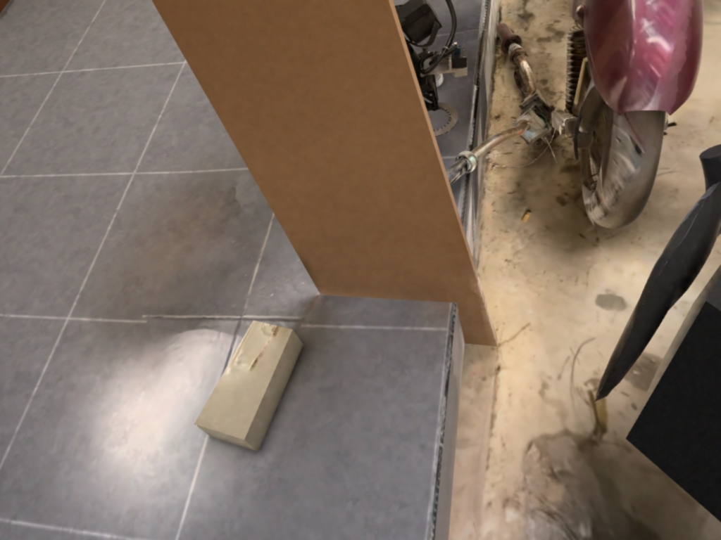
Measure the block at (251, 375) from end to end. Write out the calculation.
Real size ≈ 22.1 cm
Opposite edges: (224, 440), (274, 324)
Size in the image = sqrt((274 - 224)^2 + (440 - 324)^2) = 126 px
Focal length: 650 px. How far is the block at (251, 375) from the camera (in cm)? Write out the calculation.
Distance from the camera = focal length * real size / size in the image = 650 * 22.1 / 126 = 114.0 cm
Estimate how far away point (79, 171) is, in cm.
168.3
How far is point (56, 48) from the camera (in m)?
2.04
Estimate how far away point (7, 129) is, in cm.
185.8
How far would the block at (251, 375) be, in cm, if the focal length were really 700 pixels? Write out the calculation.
Distance from the camera = focal length * real size / size in the image = 700 * 22.1 / 126 = 122.8 cm
